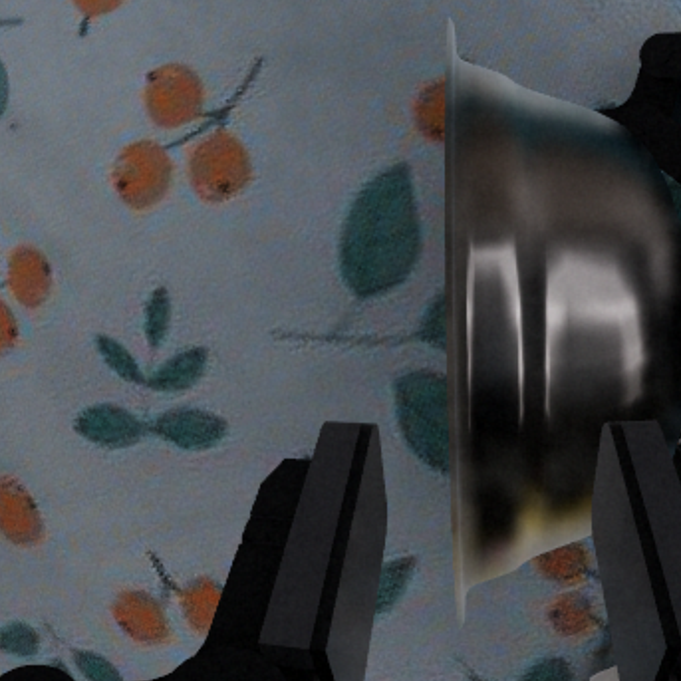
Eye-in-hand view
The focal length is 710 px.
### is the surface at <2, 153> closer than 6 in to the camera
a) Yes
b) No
b)

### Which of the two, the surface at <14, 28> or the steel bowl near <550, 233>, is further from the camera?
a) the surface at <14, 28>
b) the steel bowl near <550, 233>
a)

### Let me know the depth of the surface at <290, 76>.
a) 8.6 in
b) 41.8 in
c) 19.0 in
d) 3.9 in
a)

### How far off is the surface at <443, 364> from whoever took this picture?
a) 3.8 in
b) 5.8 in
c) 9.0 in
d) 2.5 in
c)

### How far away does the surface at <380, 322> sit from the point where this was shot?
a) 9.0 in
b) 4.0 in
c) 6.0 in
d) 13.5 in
a)

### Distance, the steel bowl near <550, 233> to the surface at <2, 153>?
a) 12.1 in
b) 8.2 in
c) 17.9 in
b)

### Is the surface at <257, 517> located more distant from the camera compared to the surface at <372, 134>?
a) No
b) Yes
a)

